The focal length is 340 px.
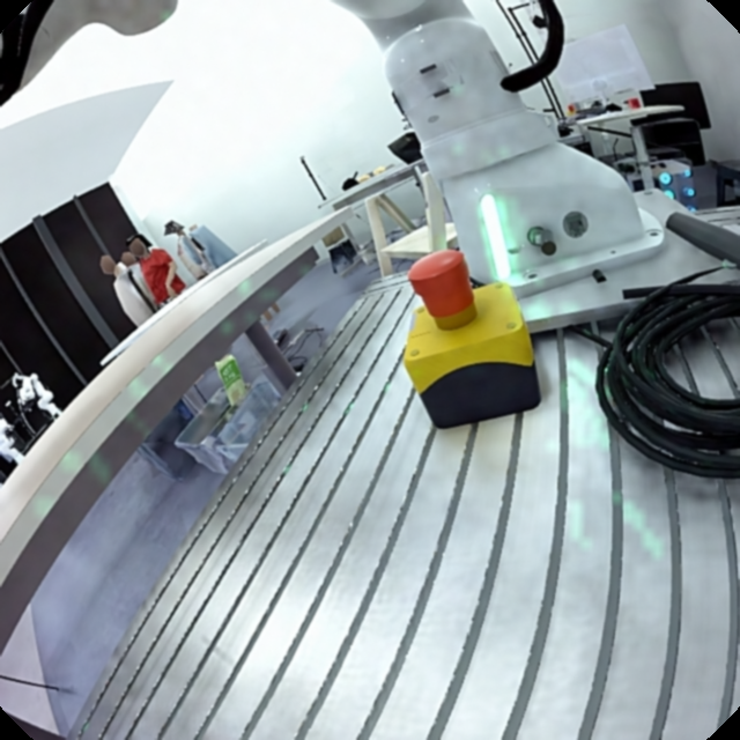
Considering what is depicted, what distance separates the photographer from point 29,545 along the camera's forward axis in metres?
0.167

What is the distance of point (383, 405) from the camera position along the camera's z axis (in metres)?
0.286

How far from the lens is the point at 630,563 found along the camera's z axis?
104mm

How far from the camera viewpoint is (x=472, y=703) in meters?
0.090

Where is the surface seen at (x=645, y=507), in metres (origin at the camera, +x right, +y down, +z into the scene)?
(0.132, 0.066, 0.119)

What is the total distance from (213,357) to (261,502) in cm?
19.5

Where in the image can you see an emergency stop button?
[491, 363]

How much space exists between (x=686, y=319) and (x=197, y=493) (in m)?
2.102

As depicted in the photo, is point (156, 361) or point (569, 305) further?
point (156, 361)

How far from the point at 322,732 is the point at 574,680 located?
0.115 m

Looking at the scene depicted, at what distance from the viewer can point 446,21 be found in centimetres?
18.0

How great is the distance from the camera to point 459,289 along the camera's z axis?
0.192 metres

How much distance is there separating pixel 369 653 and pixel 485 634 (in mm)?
57

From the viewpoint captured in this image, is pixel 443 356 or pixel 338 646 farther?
pixel 443 356

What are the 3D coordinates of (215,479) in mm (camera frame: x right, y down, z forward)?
(-872, 617, 1748)

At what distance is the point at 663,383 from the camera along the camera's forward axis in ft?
0.465

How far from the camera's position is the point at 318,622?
0.153 meters
